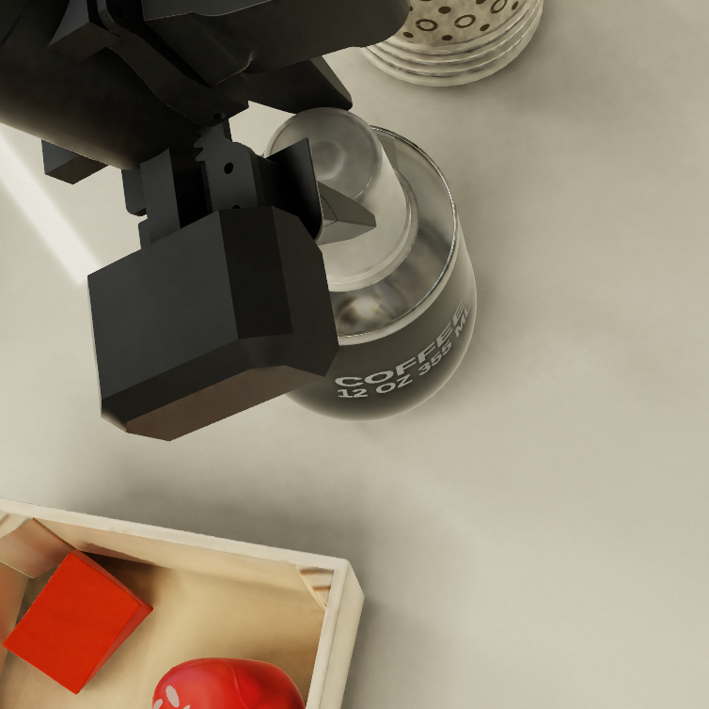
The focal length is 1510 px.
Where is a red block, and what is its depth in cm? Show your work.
Position in the image: (98, 605)
Edge pixels: (43, 672), (113, 577)
Apparent size = sqrt((113 - 43)^2 + (672 - 577)^2) = 118 px
Actual size ≈ 4.1 cm
Depth = focal length * actual size / apparent size = 1510 * 4.1 / 118 = 52.5 cm
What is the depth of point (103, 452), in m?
0.60
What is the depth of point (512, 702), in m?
0.56
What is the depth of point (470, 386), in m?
0.60
